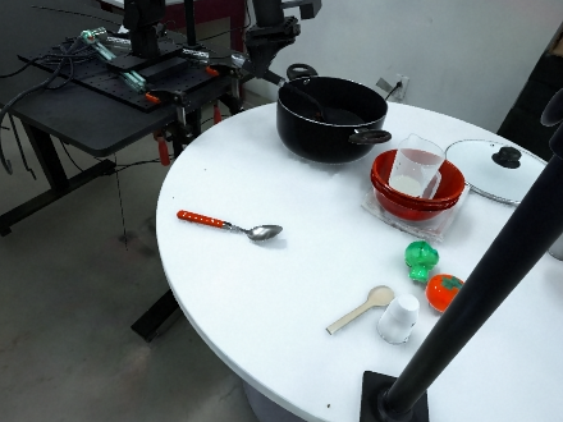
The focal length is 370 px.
range to pixel column 306, row 23:
2043 millimetres
the wooden spoon at pixel column 383, row 298 distance from viewpoint:
551 millimetres
3D dist pixel column 252, row 88 to the clear measuring cup at pixel column 420, row 155:
2020 millimetres
